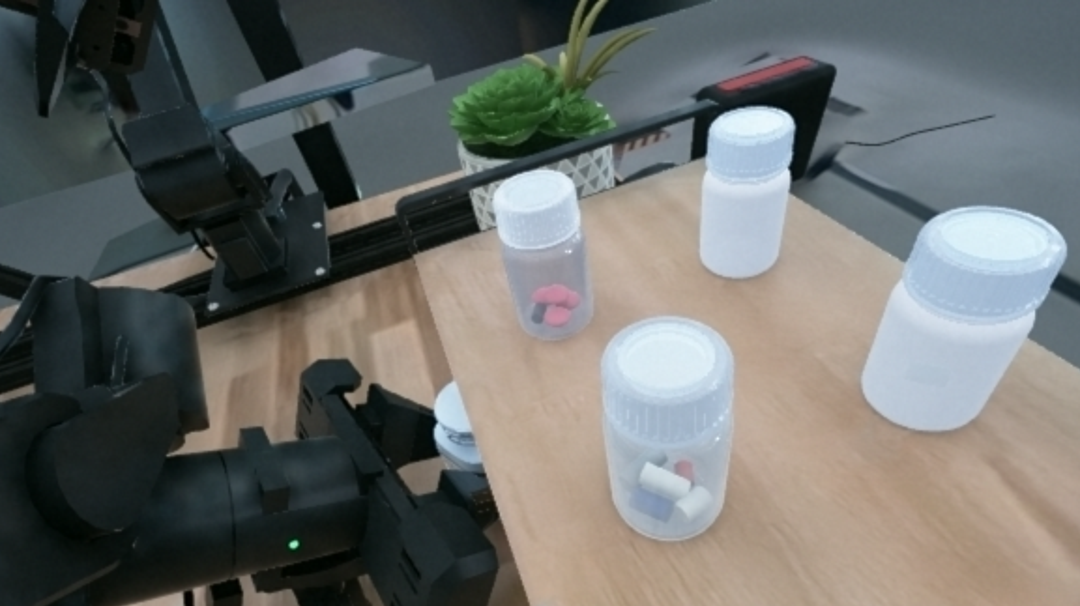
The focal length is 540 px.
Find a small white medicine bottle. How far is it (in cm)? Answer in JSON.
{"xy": [734, 229], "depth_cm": 22.3}
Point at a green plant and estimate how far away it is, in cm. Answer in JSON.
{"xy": [506, 105], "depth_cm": 42.2}
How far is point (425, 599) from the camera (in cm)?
21.3
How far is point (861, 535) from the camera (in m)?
0.153
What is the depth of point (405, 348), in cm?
48.2
